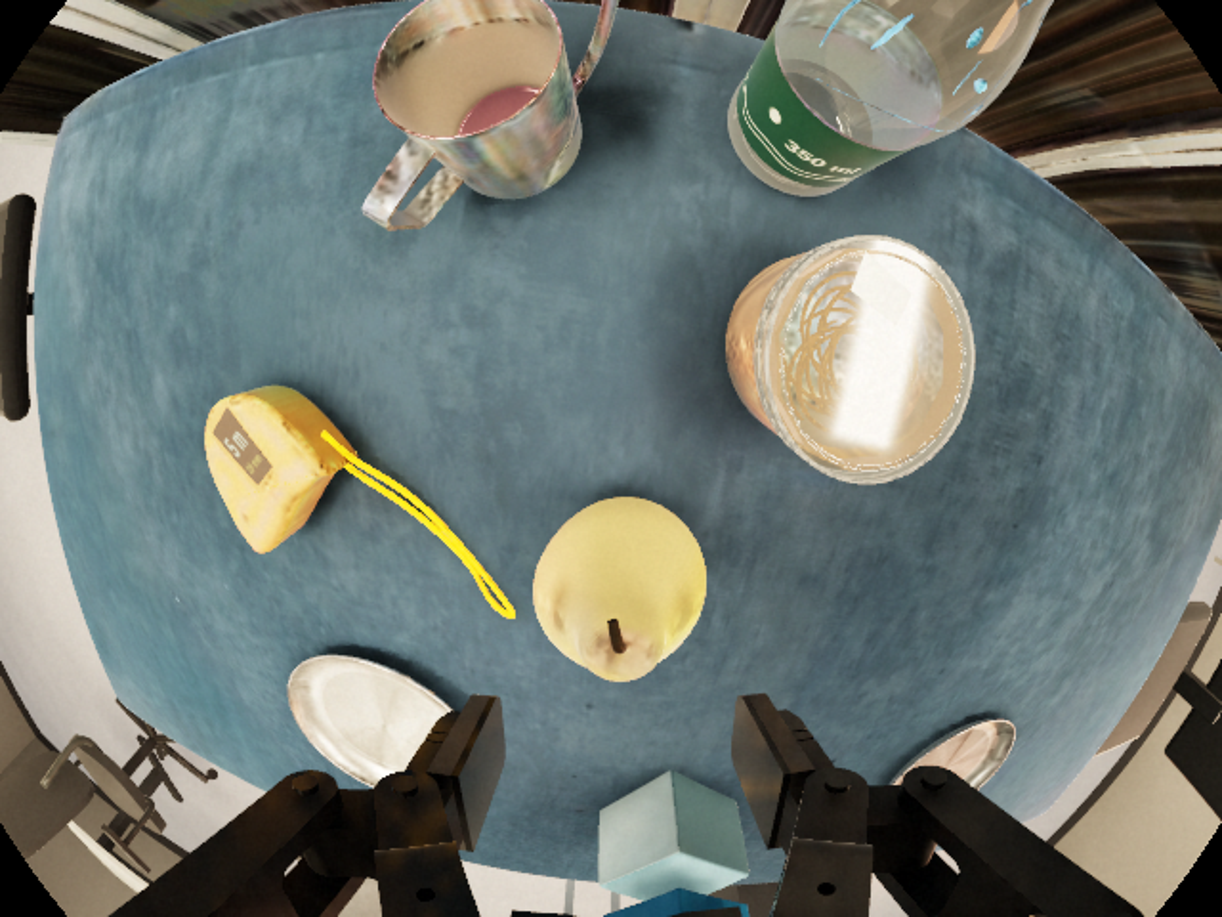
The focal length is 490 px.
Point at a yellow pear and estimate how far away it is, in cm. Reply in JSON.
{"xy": [606, 595], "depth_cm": 15.0}
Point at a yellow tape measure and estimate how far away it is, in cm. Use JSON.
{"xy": [275, 490], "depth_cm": 18.6}
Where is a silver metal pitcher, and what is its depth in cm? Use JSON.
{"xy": [466, 60], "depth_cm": 13.3}
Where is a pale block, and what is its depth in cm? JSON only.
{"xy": [699, 851], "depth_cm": 21.8}
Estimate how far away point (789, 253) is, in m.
0.186
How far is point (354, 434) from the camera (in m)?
0.211
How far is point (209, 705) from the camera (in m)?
0.280
